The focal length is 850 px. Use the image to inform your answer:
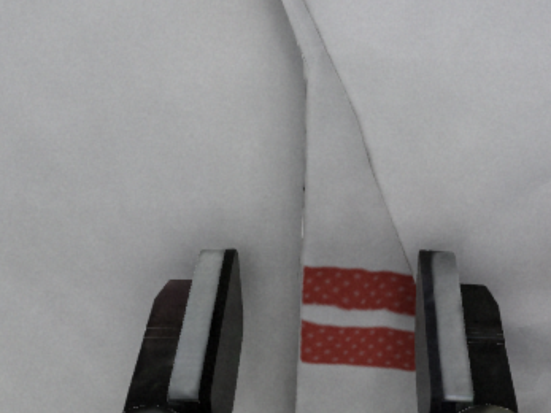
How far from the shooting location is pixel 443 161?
13.9 cm

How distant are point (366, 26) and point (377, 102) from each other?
13mm

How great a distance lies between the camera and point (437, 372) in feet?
0.419

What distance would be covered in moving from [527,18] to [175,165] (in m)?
0.067

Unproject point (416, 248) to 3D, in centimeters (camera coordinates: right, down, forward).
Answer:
(2.5, 0.8, 15.2)

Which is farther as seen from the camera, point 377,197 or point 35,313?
point 35,313

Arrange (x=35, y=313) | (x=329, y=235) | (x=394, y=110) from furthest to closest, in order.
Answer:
(x=35, y=313) → (x=329, y=235) → (x=394, y=110)

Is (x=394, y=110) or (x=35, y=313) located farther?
(x=35, y=313)

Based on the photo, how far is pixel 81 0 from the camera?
0.450 feet

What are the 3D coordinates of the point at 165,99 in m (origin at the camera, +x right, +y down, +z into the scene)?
(-0.019, -0.018, 0.147)

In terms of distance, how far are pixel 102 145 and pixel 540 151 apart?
76 mm

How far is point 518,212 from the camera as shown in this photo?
0.145m

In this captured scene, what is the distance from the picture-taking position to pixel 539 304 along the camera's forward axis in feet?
0.524

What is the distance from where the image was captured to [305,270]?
0.529ft

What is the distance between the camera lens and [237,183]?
0.514 ft

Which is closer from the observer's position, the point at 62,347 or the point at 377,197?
the point at 377,197

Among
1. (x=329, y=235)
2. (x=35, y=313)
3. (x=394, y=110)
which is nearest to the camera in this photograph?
(x=394, y=110)

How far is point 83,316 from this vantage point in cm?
17.8

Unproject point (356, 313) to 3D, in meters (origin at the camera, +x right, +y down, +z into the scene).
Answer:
(0.016, 0.021, 0.166)

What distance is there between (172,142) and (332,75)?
0.035 metres

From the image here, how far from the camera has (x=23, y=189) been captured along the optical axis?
0.525ft

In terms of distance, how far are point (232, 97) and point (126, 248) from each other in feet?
0.131

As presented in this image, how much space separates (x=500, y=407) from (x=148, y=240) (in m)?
0.075
